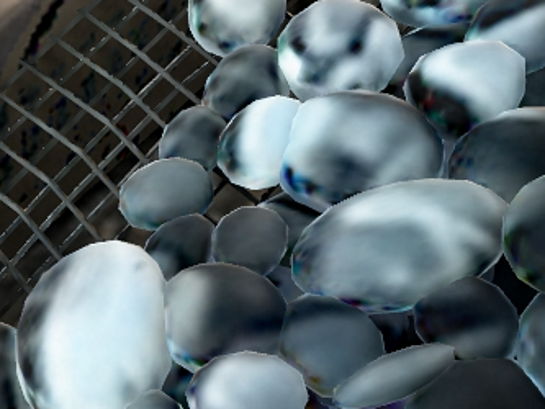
Of the two, the point at [205, 368] and the point at [483, 53], which is closest to the camera?
(A) the point at [205, 368]
(B) the point at [483, 53]
-> (A)
Of the two, the point at [85, 130] and the point at [540, 332], which is closest to the camera?
(A) the point at [85, 130]
(B) the point at [540, 332]
-> (B)
Of the two, the point at [408, 277] and the point at [303, 7], which is closest to the camera?
(A) the point at [408, 277]
(B) the point at [303, 7]
-> (A)
What's the distance from my viewpoint to the point at [310, 306]?
(A) 9.8 inches
(B) 4.9 inches
(C) 1.2 inches
(D) 2.4 inches
-> (B)
How far is the point at [540, 332] from the point at [85, 130]?
(A) 7.2 inches
(B) 11.5 inches
(C) 2.8 inches
(D) 4.5 inches
-> (D)
